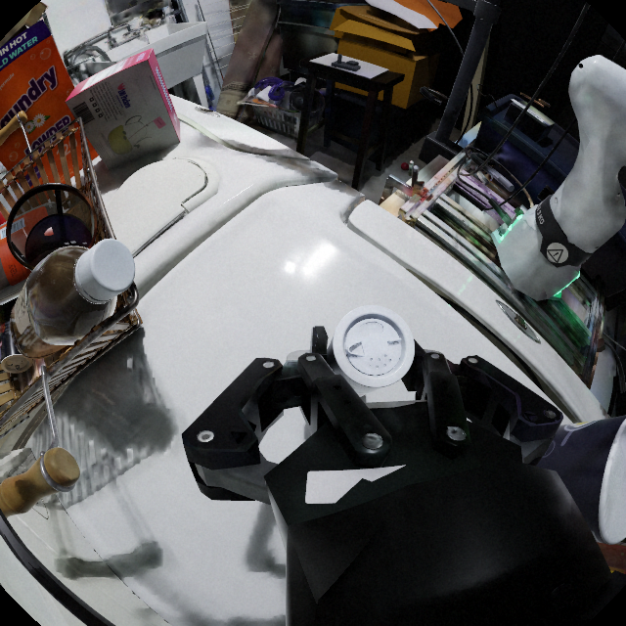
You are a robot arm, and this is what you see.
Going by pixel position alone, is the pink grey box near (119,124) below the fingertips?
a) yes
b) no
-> b
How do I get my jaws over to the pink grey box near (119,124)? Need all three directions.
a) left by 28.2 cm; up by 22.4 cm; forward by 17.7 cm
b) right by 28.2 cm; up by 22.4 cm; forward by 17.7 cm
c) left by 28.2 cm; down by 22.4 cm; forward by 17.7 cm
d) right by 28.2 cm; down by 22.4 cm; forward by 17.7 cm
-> a
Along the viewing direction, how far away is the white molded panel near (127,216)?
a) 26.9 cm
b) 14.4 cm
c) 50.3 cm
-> a
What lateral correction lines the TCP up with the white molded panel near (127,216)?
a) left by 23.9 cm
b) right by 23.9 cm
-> a
